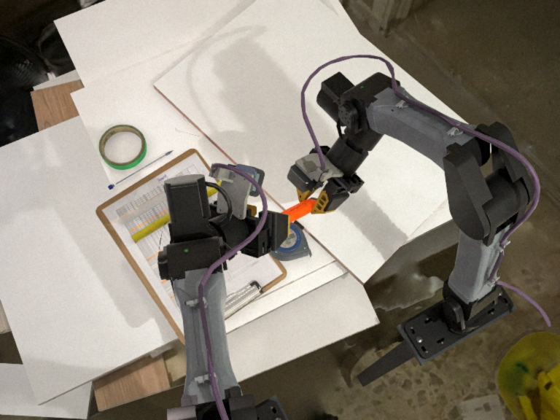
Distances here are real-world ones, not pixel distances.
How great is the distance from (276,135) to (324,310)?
35.2cm

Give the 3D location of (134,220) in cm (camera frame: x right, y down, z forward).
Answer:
(-27.5, 2.0, 120.2)

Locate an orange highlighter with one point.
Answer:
[293,210]

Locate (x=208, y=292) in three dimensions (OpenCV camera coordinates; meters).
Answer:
(-0.086, 0.098, 0.757)

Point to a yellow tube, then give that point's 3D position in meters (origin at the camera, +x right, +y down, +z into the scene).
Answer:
(164, 219), at (-0.218, 0.019, 1.199)

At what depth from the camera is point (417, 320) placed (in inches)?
44.71

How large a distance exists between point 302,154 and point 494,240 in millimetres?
477

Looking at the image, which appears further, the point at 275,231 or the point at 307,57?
the point at 307,57

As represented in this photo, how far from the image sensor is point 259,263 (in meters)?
1.180

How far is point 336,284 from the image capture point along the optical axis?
123.1 centimetres

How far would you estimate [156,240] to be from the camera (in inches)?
46.87

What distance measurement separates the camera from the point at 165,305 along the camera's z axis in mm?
1150

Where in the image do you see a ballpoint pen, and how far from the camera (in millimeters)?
(119, 181), 1223 millimeters

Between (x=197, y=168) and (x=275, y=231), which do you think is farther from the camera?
(x=197, y=168)

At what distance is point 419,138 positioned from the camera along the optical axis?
0.858m

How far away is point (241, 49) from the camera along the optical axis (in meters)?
1.316

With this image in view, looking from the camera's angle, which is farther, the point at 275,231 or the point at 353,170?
the point at 353,170

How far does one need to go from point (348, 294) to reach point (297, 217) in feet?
0.768

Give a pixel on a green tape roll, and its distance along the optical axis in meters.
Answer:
(144, 150), 1.235 meters

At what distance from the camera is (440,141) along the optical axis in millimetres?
818

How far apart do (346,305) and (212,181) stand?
35.2 centimetres
